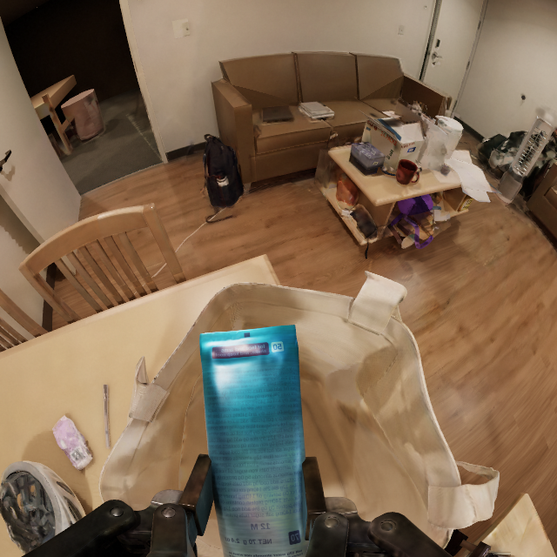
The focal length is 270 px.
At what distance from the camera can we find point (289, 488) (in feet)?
0.305

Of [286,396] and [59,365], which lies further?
[59,365]

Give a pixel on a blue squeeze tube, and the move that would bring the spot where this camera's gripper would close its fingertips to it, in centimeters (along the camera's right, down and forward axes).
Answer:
(261,452), offset (0.2, -1.7, -0.7)

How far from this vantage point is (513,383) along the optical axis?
1.126 m

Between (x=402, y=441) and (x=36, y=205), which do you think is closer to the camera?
(x=402, y=441)

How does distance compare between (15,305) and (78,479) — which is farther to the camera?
(15,305)

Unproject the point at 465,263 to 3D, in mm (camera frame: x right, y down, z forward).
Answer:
(1288, -105, 1586)

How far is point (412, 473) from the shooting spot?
164 mm

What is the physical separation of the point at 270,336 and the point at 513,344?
1.903 metres

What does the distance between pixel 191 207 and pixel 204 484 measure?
6.425 feet

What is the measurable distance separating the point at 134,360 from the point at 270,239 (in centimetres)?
126.7

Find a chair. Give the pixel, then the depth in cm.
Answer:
[70, 243], 60.3 cm

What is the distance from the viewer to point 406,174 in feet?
4.110

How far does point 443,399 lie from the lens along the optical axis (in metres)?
1.134

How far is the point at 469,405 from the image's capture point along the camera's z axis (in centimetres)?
110.0

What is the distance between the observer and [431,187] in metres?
1.326

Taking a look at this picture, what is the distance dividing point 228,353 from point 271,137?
1.780 m

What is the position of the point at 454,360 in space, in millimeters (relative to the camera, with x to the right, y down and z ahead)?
(966, 451, 1241)

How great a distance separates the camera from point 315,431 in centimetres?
44.2
